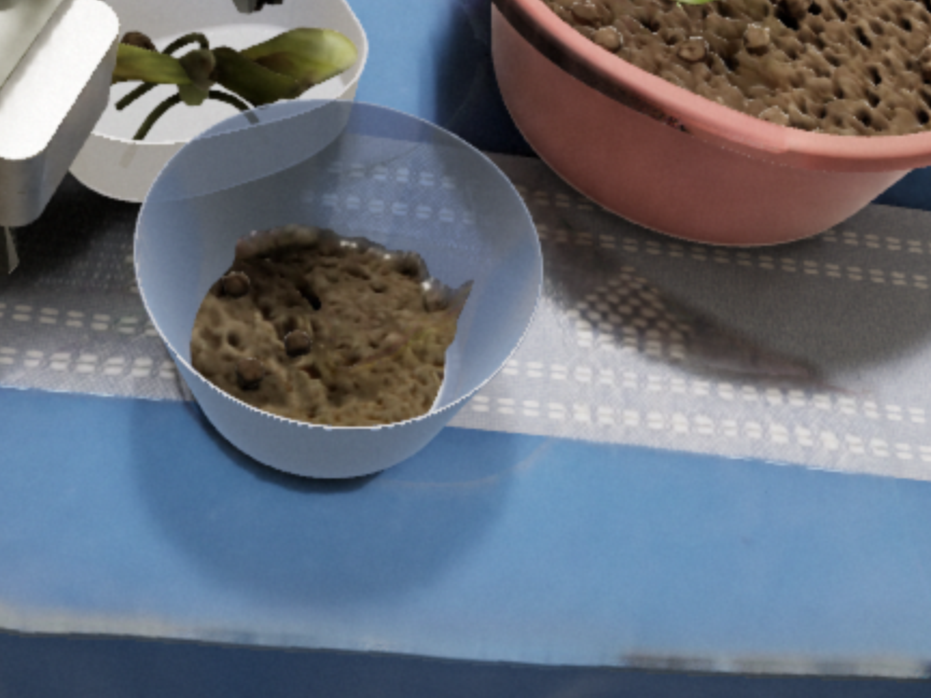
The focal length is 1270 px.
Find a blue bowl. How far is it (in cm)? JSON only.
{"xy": [317, 253], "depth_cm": 62.7}
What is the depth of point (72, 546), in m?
0.539
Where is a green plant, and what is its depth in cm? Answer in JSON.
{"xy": [307, 61], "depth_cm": 61.6}
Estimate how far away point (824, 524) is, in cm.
60.3
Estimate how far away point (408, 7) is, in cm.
73.7
